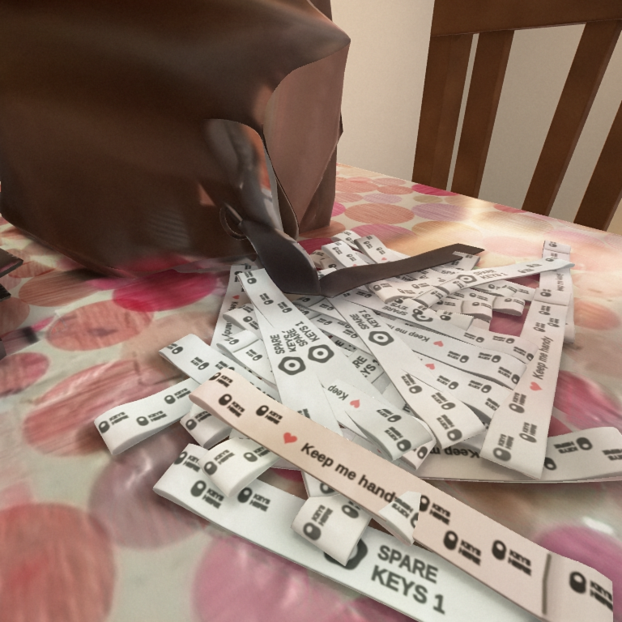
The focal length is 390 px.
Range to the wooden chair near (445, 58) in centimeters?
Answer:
Its depth is about 50.2 cm.
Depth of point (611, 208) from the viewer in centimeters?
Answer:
It's roughly 40.2 cm from the lens.
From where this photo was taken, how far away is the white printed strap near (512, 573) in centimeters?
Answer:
Approximately 10.9 cm.
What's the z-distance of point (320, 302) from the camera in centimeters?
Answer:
Roughly 23.6 cm from the viewpoint.
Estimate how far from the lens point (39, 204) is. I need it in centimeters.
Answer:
Around 26.0 cm.
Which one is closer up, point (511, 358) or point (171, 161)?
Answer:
Point (511, 358), I think.
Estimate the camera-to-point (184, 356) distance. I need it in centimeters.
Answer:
19.6 cm or so.
